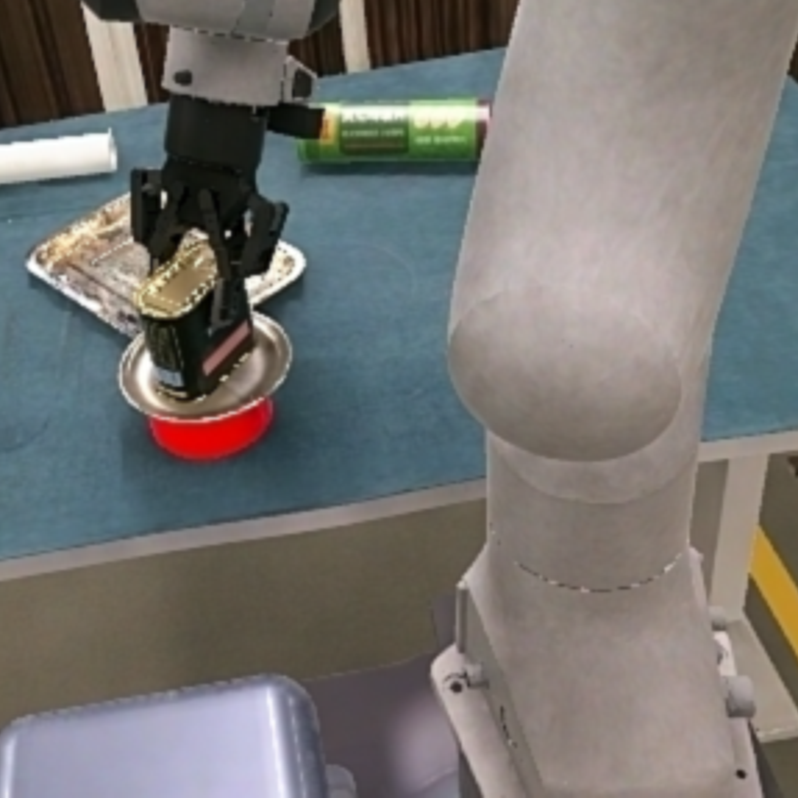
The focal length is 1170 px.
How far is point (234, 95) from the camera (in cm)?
82.9
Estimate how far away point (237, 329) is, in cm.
92.2
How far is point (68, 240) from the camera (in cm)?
120.9
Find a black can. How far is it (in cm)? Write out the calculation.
Pixel: (176, 362)
Opposite edges: (178, 250), (216, 392)
Size in pixels = sqrt((216 - 178)**2 + (392 - 250)**2) = 147 px
Actual size ~ 11.5 cm
Depth = focal length * actual size / size in pixels = 1170 * 11.5 / 147 = 91.5 cm
